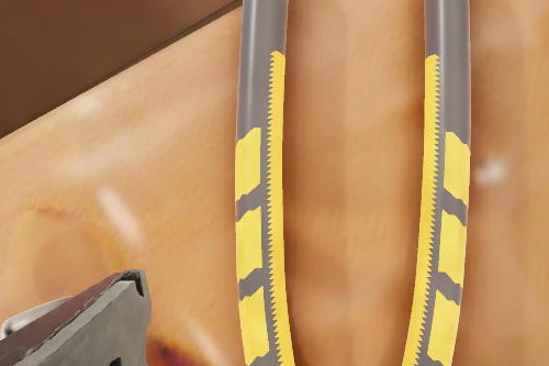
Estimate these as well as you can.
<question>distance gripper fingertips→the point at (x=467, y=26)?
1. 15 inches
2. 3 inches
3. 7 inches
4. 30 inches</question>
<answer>2. 3 inches</answer>
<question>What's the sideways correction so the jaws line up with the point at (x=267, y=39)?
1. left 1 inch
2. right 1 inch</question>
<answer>1. left 1 inch</answer>
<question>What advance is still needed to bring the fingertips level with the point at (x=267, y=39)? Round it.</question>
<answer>3 inches</answer>
